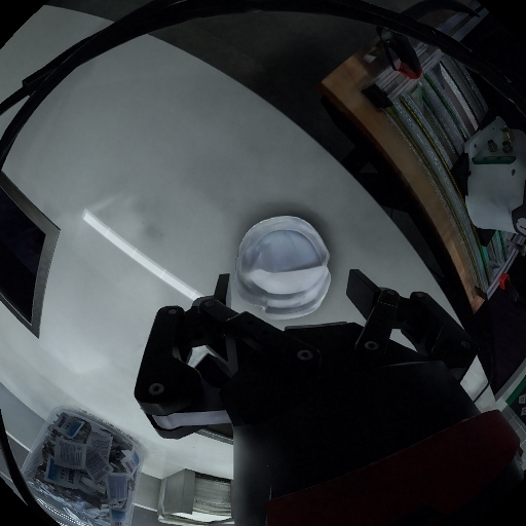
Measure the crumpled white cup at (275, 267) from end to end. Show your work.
True span ≈ 7.5 cm
Edges: (234, 267), (327, 267)
Span in the image = 327 - 234 = 93 px
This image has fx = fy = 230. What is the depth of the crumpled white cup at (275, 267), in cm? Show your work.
Distance from the camera = focal length · true span / span in the image = 230 · 7.5 / 93 = 18.5 cm
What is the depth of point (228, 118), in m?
0.156
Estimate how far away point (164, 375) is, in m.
0.068
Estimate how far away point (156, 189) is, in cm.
17.0
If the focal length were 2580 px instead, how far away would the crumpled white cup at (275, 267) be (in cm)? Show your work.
Distance from the camera = focal length · true span / span in the image = 2580 · 7.5 / 93 = 208.1 cm
